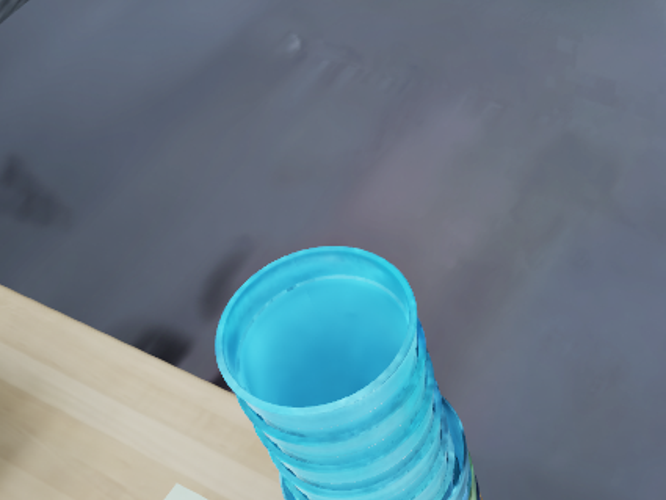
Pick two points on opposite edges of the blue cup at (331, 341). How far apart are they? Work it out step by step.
True size ≈ 7.5 cm
Edge pixels: (214, 341), (416, 341)
Size in pixels = 416 - 214 = 202 px
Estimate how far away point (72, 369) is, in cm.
80.2
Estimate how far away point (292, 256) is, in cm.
38.5
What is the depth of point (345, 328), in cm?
41.9
